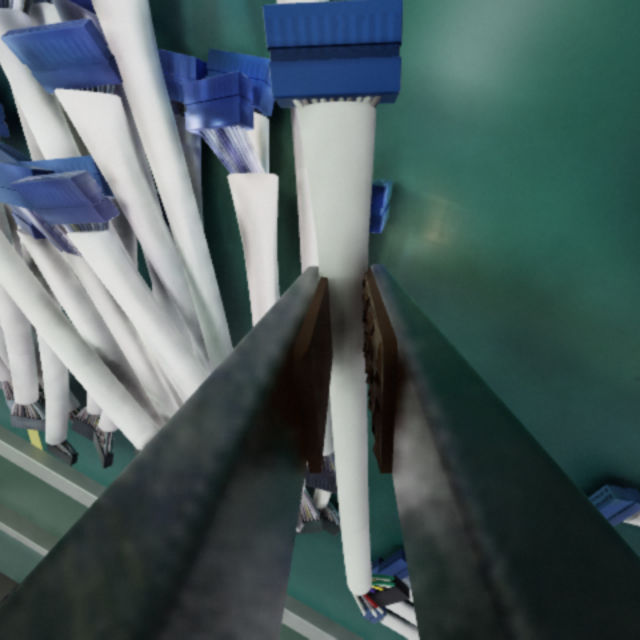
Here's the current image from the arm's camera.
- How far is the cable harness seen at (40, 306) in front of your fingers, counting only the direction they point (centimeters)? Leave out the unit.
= 4.5
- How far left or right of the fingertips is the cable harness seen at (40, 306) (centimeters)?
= left 14.9
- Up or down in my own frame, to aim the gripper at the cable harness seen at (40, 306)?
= down
